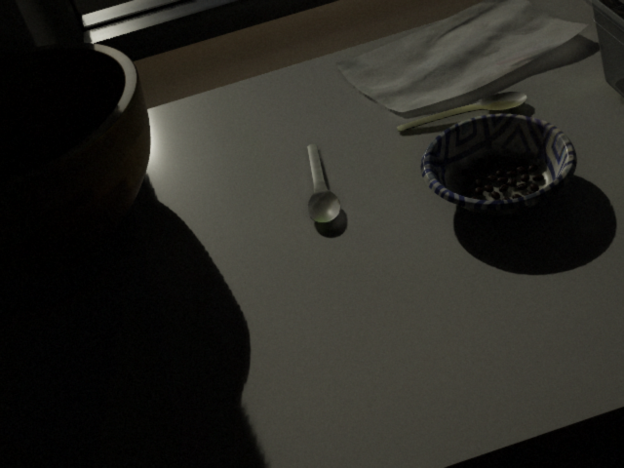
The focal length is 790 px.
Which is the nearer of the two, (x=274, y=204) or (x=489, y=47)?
(x=274, y=204)

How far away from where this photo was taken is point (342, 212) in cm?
82.5

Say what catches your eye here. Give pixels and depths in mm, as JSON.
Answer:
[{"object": "spoon", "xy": [324, 213], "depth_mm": 826}, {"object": "coffee beans", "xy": [500, 179], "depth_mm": 803}, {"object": "white paper towel", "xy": [496, 37], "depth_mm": 1021}, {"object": "patterned bowl", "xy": [556, 148], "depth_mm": 791}]

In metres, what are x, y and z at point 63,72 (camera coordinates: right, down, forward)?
(-0.294, -0.191, 0.932)

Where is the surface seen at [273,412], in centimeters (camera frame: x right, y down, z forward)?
(-3.2, 14.8, 65.0)

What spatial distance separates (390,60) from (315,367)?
0.50 metres

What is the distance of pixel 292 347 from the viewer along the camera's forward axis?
0.70 meters

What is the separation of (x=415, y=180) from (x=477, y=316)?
0.671 ft

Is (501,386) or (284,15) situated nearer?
(501,386)

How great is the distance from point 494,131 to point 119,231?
0.42m

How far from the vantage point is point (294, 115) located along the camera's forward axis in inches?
38.74

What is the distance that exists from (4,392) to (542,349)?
18.99 inches

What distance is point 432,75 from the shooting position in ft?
3.22

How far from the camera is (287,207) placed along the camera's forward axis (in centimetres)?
85.0

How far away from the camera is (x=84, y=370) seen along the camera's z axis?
728 millimetres

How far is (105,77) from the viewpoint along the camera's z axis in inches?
35.64

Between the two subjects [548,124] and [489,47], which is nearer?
[548,124]

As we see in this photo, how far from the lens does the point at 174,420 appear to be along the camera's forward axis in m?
0.66
